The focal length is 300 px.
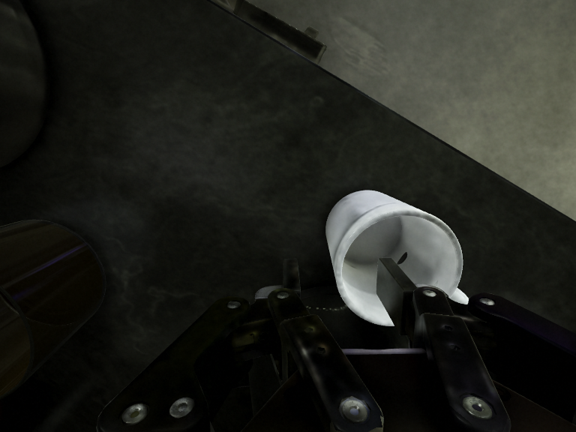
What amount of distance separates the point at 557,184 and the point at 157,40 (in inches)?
55.20

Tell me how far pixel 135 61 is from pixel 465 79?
1123 millimetres

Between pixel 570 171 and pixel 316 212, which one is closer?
pixel 316 212

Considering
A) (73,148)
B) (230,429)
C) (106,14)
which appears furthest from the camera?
(230,429)

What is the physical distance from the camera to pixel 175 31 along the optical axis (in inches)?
8.50

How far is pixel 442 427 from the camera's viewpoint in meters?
0.07

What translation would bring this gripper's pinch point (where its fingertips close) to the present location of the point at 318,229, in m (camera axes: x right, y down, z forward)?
(-0.001, -0.020, 0.088)

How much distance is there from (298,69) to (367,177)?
0.319 feet

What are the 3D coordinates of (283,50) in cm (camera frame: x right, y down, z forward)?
(-0.3, -12.0, 21.9)

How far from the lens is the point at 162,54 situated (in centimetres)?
22.0

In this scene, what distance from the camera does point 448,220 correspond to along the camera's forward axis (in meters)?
0.25

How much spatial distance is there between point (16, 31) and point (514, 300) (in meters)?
0.43

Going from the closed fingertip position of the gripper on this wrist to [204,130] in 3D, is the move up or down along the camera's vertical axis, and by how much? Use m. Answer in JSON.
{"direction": "up", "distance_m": 0.098}

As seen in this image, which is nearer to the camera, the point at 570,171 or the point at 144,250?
the point at 144,250

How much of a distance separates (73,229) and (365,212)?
241mm

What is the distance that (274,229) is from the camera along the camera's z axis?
0.832 ft

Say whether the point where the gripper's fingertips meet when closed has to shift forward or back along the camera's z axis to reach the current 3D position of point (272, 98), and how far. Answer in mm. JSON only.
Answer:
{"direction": "forward", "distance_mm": 62}

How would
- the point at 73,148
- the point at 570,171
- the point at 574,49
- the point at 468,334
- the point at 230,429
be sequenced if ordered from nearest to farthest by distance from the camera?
1. the point at 468,334
2. the point at 73,148
3. the point at 230,429
4. the point at 574,49
5. the point at 570,171

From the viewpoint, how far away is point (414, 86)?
40.34 inches

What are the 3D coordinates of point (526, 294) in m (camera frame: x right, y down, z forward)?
(0.212, 0.070, 0.267)

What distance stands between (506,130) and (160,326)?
49.14 inches

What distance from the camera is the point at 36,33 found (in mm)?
210

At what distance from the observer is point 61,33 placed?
8.54 inches

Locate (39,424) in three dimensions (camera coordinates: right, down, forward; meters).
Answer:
(-0.255, 0.214, 0.309)

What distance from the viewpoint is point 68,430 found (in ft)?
1.02

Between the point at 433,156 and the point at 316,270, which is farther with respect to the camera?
the point at 316,270

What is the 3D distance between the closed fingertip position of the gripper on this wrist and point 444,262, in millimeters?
71
